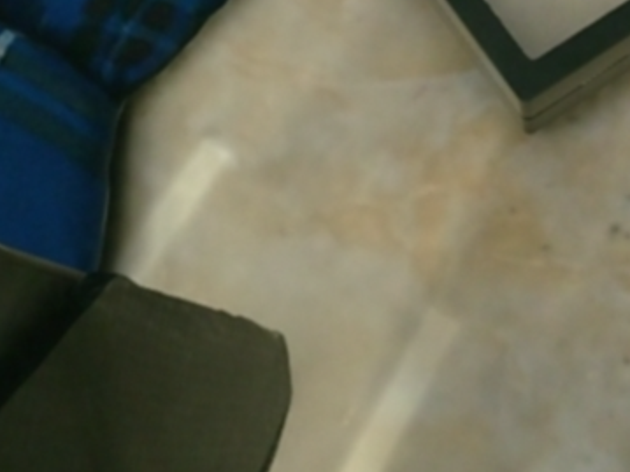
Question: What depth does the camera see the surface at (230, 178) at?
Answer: About 18.2 centimetres

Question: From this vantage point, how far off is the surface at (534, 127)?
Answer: About 15.6 centimetres

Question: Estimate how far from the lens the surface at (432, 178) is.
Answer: About 16.7 centimetres

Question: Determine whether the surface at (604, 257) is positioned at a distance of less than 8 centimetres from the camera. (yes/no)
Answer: No

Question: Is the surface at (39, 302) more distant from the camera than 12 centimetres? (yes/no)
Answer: No

